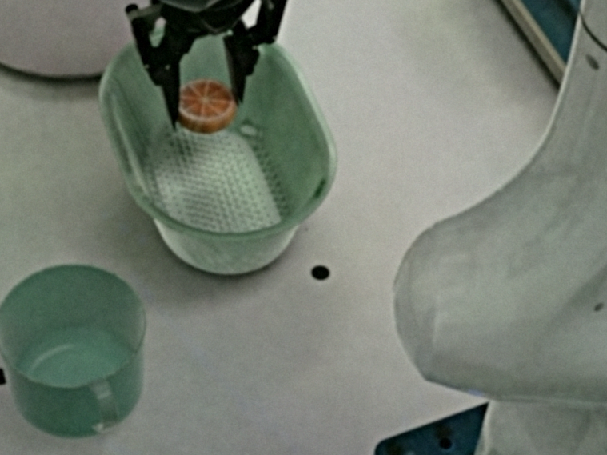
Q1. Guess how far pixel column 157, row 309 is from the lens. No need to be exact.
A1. About 134 cm

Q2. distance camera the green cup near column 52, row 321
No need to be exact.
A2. About 129 cm

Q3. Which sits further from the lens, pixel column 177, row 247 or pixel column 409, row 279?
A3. Pixel column 177, row 247

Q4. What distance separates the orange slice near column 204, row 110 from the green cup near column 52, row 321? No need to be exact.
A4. About 23 cm

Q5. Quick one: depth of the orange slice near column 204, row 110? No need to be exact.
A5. About 137 cm

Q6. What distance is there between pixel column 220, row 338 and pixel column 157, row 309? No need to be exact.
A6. About 6 cm

